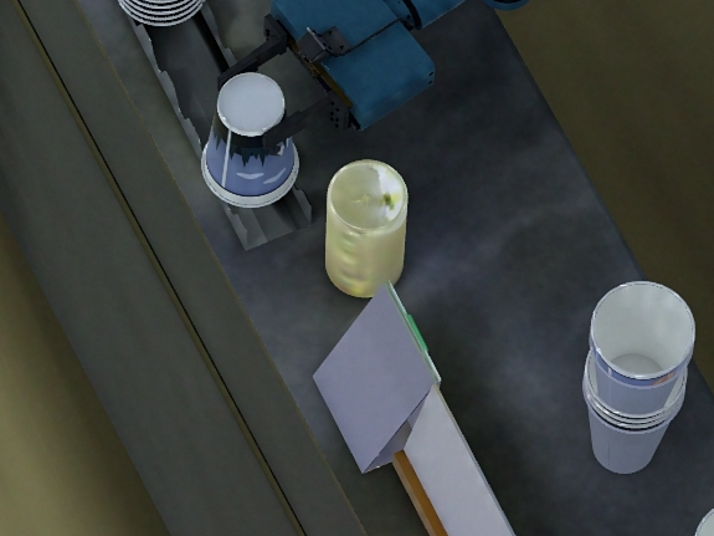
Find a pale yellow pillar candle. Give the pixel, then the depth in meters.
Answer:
[352,230], 4.426 meters

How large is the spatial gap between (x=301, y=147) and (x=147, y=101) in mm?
153

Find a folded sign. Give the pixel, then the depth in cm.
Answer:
[366,382], 444.9 cm

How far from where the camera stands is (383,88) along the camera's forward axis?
4450 millimetres

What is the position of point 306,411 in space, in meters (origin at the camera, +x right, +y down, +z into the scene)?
(-0.047, 0.131, 4.506)

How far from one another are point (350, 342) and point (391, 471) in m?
0.126

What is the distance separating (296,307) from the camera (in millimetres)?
4549

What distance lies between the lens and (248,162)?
176.66 inches

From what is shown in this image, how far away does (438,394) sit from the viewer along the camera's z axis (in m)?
4.349

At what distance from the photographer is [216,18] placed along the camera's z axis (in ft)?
15.333

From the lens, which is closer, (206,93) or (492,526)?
(492,526)

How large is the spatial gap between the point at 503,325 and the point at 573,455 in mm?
144

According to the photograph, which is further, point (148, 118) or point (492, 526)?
point (148, 118)

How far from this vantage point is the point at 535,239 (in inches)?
180.42

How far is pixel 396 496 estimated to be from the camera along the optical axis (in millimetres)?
4472

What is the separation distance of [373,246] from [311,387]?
0.508 ft

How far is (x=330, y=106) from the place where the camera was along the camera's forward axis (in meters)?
4.462

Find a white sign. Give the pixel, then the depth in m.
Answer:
[463,522], 4.386 m

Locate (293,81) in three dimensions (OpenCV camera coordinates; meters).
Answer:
(-0.060, -0.177, 4.647)
